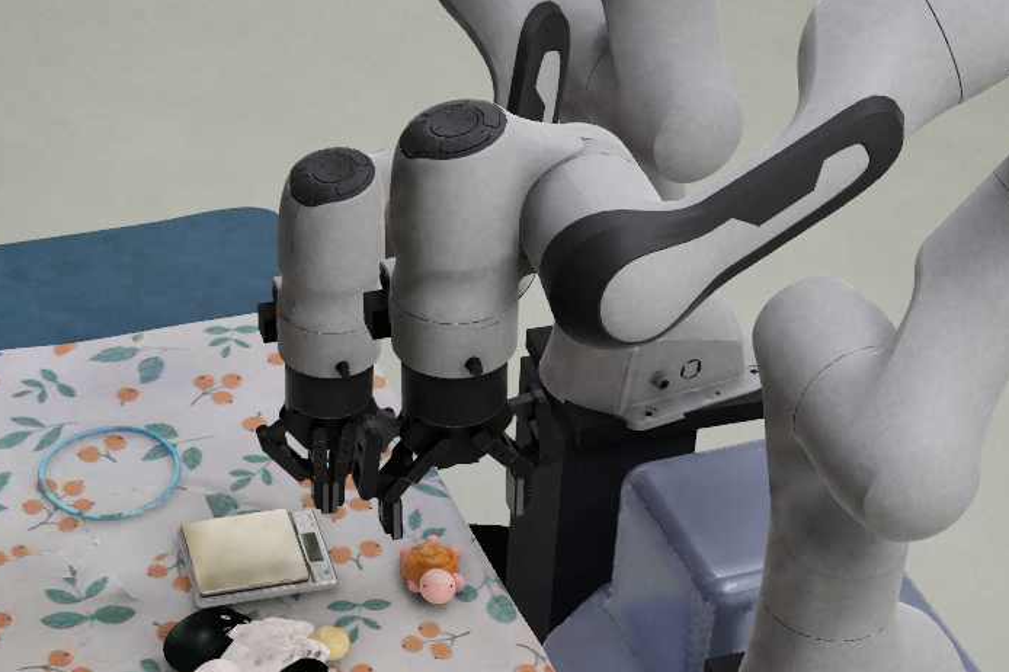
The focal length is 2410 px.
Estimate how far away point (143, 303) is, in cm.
249.8
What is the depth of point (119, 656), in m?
2.080
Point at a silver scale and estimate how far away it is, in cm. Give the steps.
Pixel: (290, 565)
Opposite edges: (186, 566), (325, 545)
Size in the image = sqrt((325 - 186)**2 + (566 - 545)**2) = 141 px
Physical size ~ 12.8 cm
Depth = focal length * physical size / size in the image = 2410 * 12.8 / 141 = 218.8 cm
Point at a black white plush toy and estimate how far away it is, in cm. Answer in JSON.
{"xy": [276, 653], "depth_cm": 199.5}
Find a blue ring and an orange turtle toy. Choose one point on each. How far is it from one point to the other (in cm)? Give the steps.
Blue ring: pixel (69, 509), depth ~ 222.4 cm
Orange turtle toy: pixel (436, 576), depth ~ 212.9 cm
Gap across the image ~ 34.5 cm
Depth gap = 222.4 - 212.9 = 9.5 cm
Distance = sqrt(gap across the image**2 + depth gap**2) = sqrt(34.5**2 + 9.5**2) = 35.8 cm
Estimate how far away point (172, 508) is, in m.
2.239
